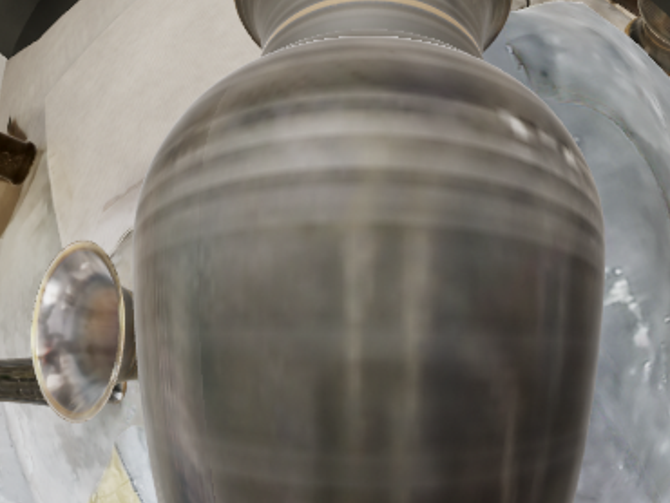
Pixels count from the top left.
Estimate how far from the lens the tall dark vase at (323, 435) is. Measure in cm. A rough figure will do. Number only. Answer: 4
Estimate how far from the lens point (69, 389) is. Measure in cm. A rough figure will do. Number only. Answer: 21
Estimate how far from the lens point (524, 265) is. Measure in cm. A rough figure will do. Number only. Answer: 4
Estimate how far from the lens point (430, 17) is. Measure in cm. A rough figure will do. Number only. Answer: 7
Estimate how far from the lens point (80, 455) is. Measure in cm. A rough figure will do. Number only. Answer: 63
